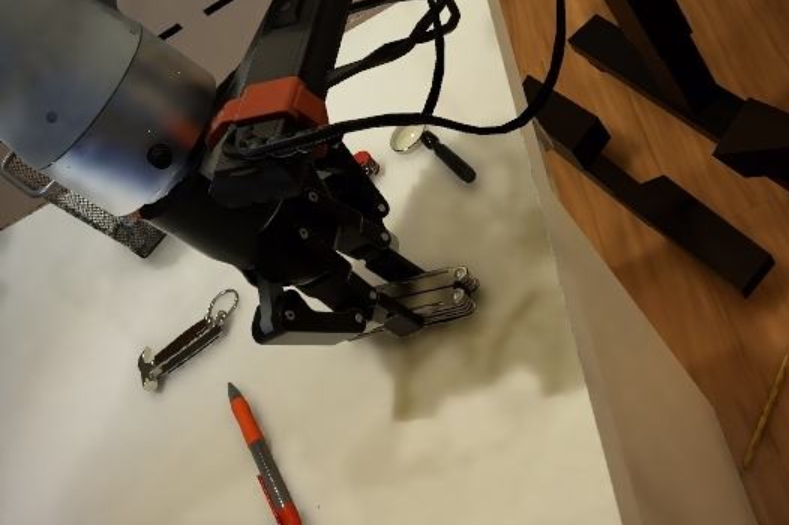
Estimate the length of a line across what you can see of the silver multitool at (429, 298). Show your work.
True size ≈ 3.2 cm
Edges: (423, 273), (436, 323)
Apparent size = √((436 − 423)² + (323 − 273)²) = 52 px
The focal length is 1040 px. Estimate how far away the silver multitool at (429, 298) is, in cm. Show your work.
Depth = focal length × true size ÷ apparent size = 1040 × 3.2 ÷ 52 = 64.0 cm
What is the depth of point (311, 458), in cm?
60.3
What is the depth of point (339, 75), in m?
0.497
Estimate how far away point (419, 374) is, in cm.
60.2
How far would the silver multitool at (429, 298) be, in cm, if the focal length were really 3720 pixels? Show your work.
Depth = focal length × true size ÷ apparent size = 3720 × 3.2 ÷ 52 = 228.9 cm
